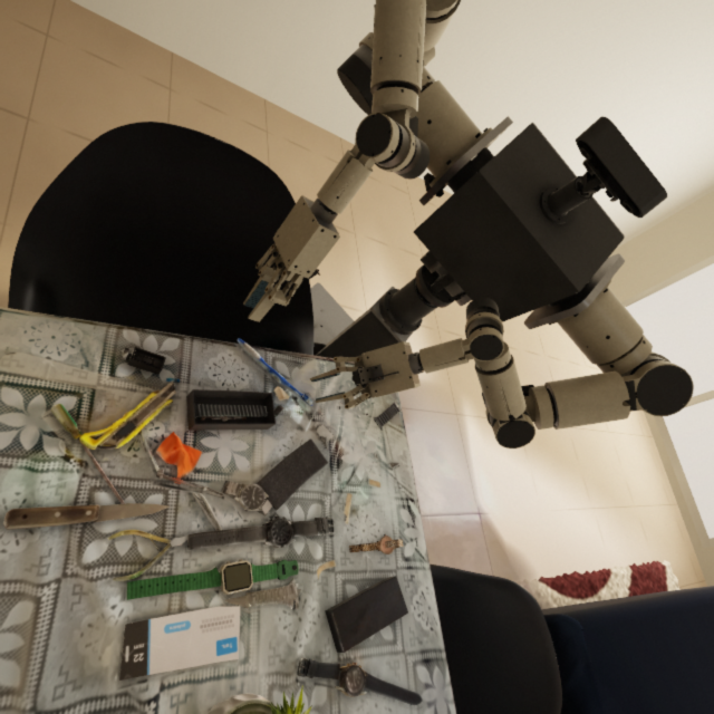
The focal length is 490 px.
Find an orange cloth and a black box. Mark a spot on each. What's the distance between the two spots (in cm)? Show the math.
Orange cloth: at (186, 453), depth ~ 78.9 cm
Black box: at (244, 397), depth ~ 89.4 cm
Offset in the image plane ~ 10.7 cm
Depth offset = 89.4 - 78.9 = 10.5 cm
Distance = sqrt(offset in the image plane**2 + depth offset**2) = sqrt(10.7**2 + 10.5**2) = 15.0 cm
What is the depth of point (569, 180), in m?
0.922
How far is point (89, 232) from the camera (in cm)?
107.3
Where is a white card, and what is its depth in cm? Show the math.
Pixel: (140, 647)
Edge pixels: (122, 651), (239, 630)
Apparent size = sqrt((239 - 122)**2 + (651 - 630)**2) = 119 px
Real size ~ 16.0 cm
Depth = focal length * real size / apparent size = 490 * 16.0 / 119 = 65.9 cm
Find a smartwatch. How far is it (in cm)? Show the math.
Pixel: (232, 584)
Edge pixels: (127, 598), (297, 563)
Apparent size = sqrt((297 - 127)**2 + (598 - 563)**2) = 174 px
Real size ~ 26.2 cm
Depth = focal length * real size / apparent size = 490 * 26.2 / 174 = 73.8 cm
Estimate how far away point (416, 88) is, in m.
0.663
